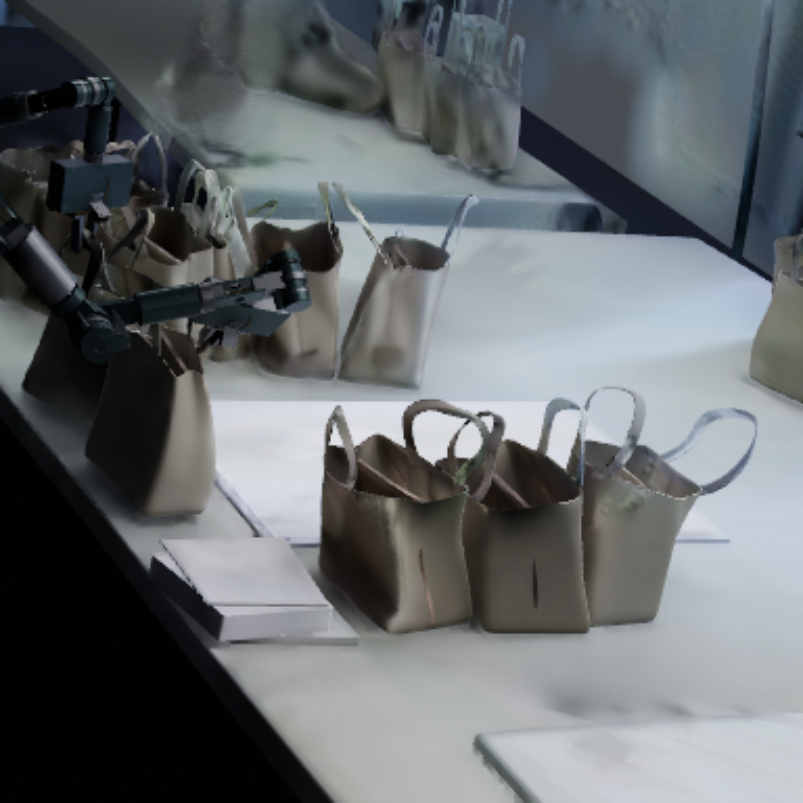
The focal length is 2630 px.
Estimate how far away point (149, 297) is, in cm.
413.7
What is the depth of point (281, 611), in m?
4.072
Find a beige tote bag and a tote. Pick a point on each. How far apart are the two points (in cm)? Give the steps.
Beige tote bag: at (174, 454), depth ≈ 439.8 cm
Tote: at (534, 532), depth ≈ 418.8 cm
Offset across the image ≈ 59.1 cm
Depth offset = 439.8 − 418.8 = 21.0 cm
Distance = √(offset across the image² + depth offset²) = √(59.1² + 21.0²) = 62.7 cm
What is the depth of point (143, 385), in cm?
444.2
